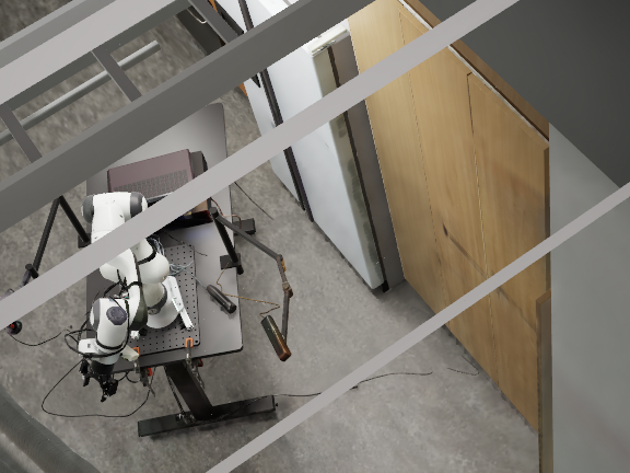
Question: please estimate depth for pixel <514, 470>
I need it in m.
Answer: Looks like 4.82m.

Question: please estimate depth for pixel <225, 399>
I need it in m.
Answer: Looks like 5.23m.

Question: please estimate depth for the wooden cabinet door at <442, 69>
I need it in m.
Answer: Looks like 3.36m.

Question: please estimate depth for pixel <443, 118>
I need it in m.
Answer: Looks like 3.59m.

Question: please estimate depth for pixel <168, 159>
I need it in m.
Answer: Looks like 4.80m.

